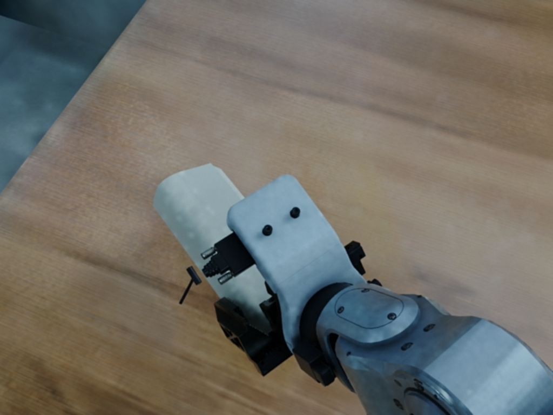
1. In this picture, how far from the camera is the spot at pixel [318, 256]? Roughly is fine.
0.34 m.
2. I want to know how far the spot at pixel [363, 253] is from the camera. Roughly is fine.
0.39 m.
3. How far is the spot at pixel [276, 345] from where the picture was taken? Roughly is fine.
0.38 m.
4. How far is it from the spot at pixel [318, 256] over to the spot at pixel [276, 345]? Roughly is fine.
0.07 m.
5. So how far away from us is the spot at pixel [378, 350] in this picture? Roughly is fine.
0.27 m.
6. Depth to the spot at pixel [315, 213], please. Roughly is fine.
0.35 m.
7. Which has more distance from the camera: the spot at pixel [383, 309] or the spot at pixel [266, 309]?
The spot at pixel [266, 309].
